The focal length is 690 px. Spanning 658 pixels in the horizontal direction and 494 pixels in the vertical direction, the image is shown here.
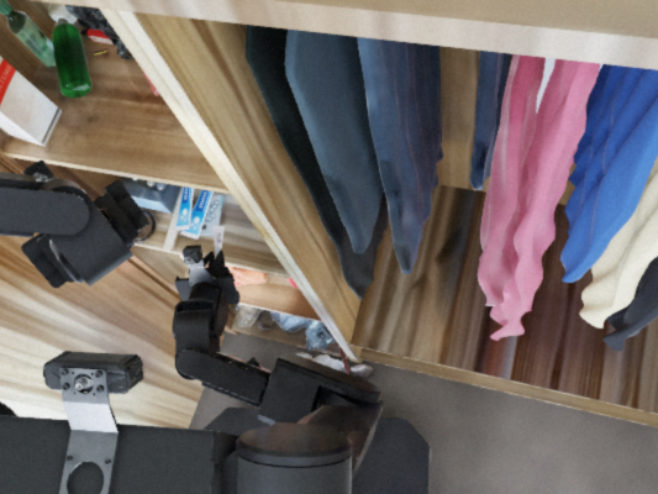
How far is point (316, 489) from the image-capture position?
658 millimetres

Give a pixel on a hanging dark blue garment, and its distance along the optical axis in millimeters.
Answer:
(396, 109), 903 millimeters

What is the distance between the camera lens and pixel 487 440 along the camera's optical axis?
6.468ft

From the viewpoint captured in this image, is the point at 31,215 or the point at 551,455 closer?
the point at 31,215

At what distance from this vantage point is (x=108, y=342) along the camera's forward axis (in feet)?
4.79

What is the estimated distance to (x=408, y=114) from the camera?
1.01 meters

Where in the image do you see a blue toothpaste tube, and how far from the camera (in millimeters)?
[185,217], 1354 millimeters

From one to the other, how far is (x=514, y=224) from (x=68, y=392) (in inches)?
26.66

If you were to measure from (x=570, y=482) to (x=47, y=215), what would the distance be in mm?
1679

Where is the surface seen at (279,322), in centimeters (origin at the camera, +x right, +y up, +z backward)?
(-14.8, -22.7, -205.8)

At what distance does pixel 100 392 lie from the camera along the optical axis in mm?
674

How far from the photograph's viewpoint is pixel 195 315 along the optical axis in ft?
3.66

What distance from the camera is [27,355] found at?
1207mm

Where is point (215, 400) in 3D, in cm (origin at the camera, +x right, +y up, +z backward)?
(-35.4, -47.8, -213.9)

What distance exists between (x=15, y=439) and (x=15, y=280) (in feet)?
1.54

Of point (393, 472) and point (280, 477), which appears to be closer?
point (280, 477)

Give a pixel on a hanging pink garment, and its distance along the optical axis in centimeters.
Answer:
(498,232), 91.9 centimeters

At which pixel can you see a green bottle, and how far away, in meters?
(68, 43), 1.020 meters

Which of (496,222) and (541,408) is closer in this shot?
(496,222)

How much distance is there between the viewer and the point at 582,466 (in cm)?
190.9

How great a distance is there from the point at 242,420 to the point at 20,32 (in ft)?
3.90
